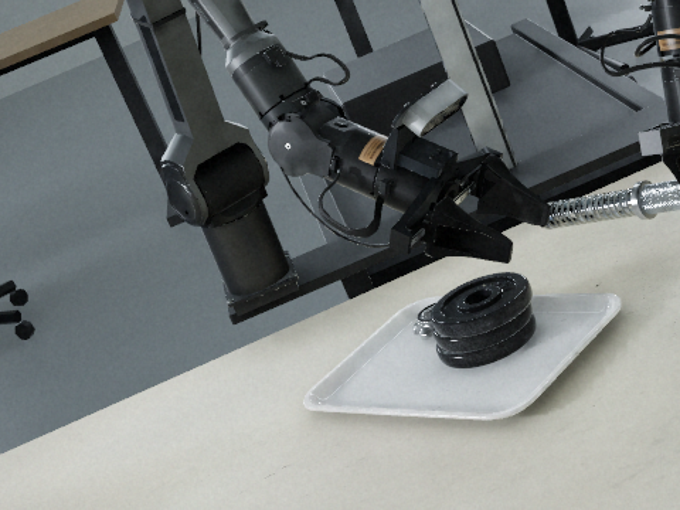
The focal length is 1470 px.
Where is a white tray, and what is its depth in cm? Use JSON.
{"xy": [377, 367], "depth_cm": 137.7}
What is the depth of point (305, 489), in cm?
122.2
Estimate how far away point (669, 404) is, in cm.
112.5
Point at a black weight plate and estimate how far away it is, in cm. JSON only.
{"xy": [471, 309], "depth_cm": 130.1}
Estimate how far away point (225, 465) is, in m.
1.32
